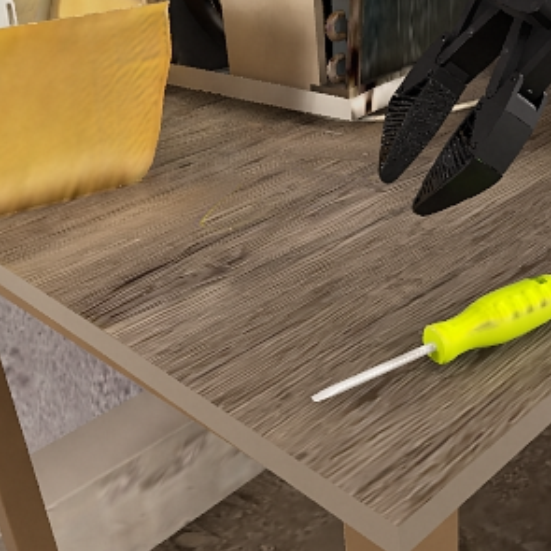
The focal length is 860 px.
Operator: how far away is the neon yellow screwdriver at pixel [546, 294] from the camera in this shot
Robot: 472 mm
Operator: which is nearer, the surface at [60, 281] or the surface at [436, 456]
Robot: the surface at [436, 456]
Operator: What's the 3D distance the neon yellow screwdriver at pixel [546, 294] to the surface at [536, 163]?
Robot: 263 mm
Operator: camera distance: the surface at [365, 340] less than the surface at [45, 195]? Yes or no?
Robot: yes
